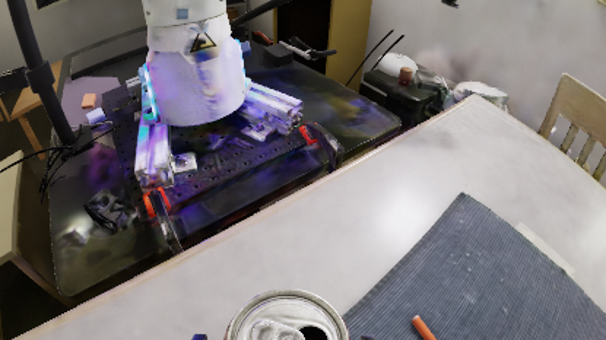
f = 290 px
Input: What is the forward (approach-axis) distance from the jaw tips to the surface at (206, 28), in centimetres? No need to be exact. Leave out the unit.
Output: 16
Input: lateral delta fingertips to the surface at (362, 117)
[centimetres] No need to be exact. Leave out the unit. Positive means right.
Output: +14
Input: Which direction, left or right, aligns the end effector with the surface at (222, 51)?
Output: left
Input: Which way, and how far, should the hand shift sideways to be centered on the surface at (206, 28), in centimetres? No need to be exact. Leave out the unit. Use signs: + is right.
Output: -10
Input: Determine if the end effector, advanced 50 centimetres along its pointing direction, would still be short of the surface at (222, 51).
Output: No.
